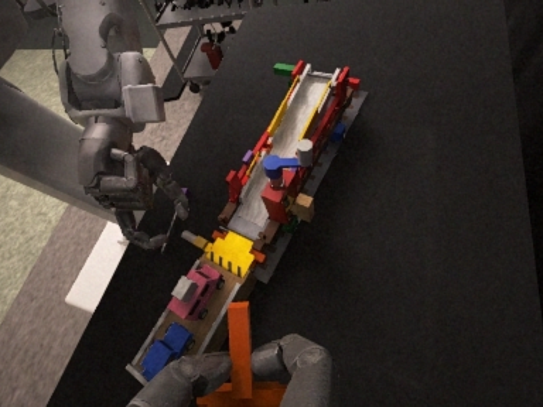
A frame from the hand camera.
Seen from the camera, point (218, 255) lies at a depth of thirty-eight centimetres.
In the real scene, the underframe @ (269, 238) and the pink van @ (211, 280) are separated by ten centimetres, point to point.
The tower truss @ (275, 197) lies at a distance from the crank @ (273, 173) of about four centimetres.
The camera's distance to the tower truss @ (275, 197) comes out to thirty-one centimetres.
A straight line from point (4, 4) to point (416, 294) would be sixty-six centimetres long.
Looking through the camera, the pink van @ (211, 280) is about thirty-three centimetres away.
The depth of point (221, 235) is thirty-nine centimetres.
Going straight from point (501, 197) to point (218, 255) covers forty-two centimetres.
